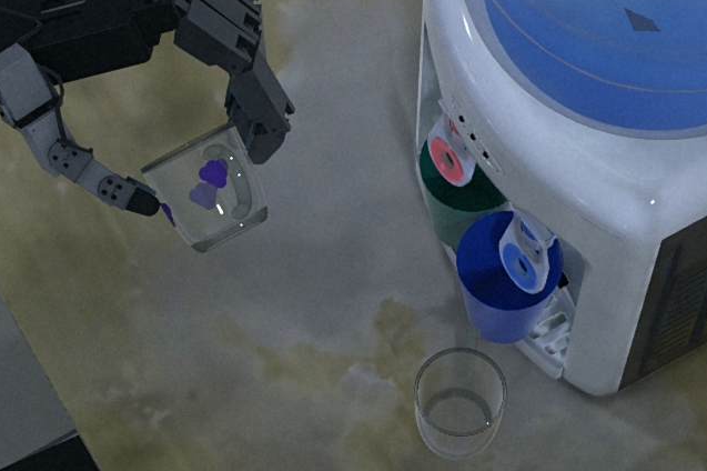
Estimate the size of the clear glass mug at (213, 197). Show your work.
Real size ≈ 7.3 cm
Opposite edges: (185, 143), (234, 236)
Size in the image = √((234 − 185)² + (236 − 143)²) = 105 px
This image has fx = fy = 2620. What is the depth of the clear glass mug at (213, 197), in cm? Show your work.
Depth = focal length × real size ÷ size in the image = 2620 × 7.3 ÷ 105 = 182.2 cm
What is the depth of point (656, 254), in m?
1.77
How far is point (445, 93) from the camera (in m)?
1.85
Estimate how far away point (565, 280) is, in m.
2.05
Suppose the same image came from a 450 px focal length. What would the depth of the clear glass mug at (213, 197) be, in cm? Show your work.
Depth = focal length × real size ÷ size in the image = 450 × 7.3 ÷ 105 = 31.3 cm
